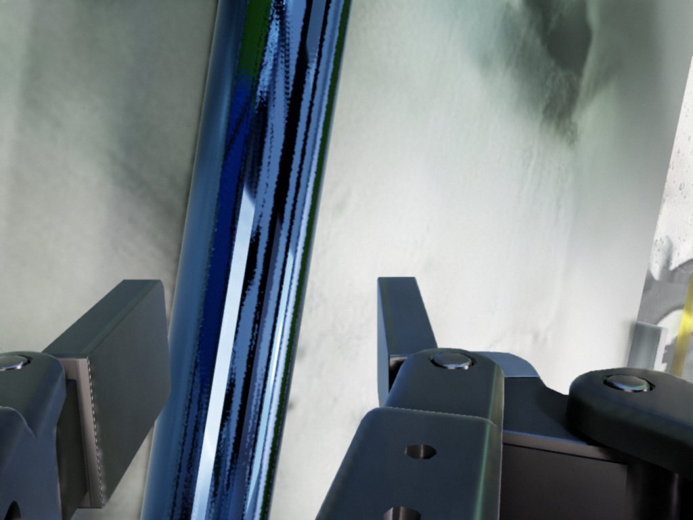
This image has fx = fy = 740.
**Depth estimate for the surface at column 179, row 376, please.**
The camera is 219 mm from the surface at column 179, row 376.

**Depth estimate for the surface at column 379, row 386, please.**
The camera is 124 mm from the surface at column 379, row 386.

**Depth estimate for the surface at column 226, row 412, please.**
The camera is 216 mm from the surface at column 226, row 412.

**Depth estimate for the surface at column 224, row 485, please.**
The camera is 218 mm from the surface at column 224, row 485.

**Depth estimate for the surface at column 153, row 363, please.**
The camera is 121 mm from the surface at column 153, row 363.

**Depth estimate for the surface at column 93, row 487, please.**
The camera is 96 mm from the surface at column 93, row 487.

